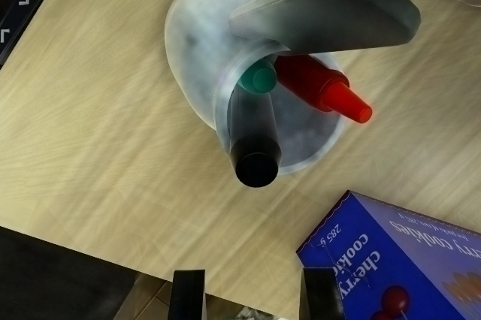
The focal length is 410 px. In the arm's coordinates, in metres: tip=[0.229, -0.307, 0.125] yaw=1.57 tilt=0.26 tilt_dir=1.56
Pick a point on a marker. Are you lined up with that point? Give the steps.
Marker: at (261, 167)
Going straight down, the gripper lands at: (186, 94)
Gap right in the image: about 0.010 m
Gap up in the image: about 0.014 m (measured parallel to the ground, though from here the point appears below the landing spot)
Image right, in the arm's axes = (cos(yaw), sin(yaw)) = (cos(1.57), sin(1.57)) = (0.001, 1.000)
Image up, in the arm's axes = (-sin(yaw), cos(yaw)) = (-1.000, 0.001)
Move = gap right * image right + gap up * image up = 0.010 * (0.001, 1.000) + 0.014 * (-1.000, 0.001) = (-0.014, 0.010) m
Target = tip + move = (0.229, -0.307) + (-0.014, 0.010) = (0.215, -0.297) m
Length of the move = sqrt((-0.014)^2 + 0.010^2) = 0.017 m
Lined up (within 0.02 m)? 0.017 < 0.02, so yes
